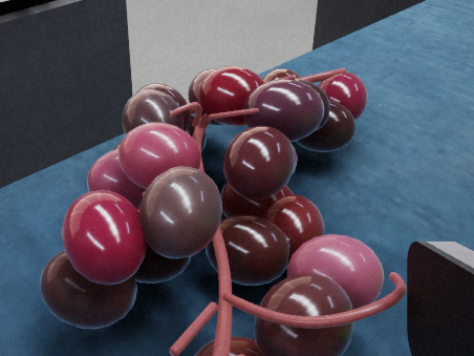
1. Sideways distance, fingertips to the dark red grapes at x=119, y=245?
Something like 1.1 centimetres to the left.
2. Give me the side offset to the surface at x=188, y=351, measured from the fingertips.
Best guess: 0.3 centimetres to the right.
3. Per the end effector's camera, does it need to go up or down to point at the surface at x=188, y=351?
Down, in the image.
